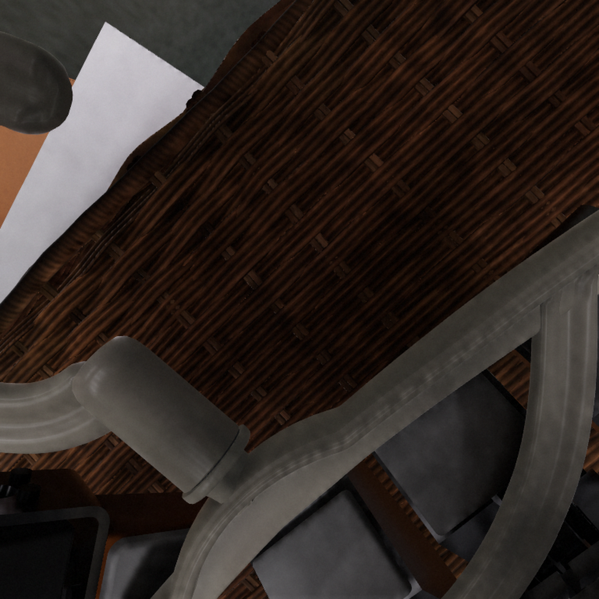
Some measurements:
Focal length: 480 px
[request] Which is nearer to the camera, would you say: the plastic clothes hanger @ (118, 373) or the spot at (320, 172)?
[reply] plastic clothes hanger @ (118, 373)
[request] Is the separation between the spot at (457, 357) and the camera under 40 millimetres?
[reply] No
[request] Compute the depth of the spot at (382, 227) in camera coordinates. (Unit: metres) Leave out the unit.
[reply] 0.152
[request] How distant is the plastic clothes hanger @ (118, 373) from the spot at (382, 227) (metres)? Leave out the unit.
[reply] 0.103
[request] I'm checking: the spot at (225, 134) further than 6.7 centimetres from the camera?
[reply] Yes
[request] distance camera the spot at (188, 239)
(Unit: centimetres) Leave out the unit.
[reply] 15.6
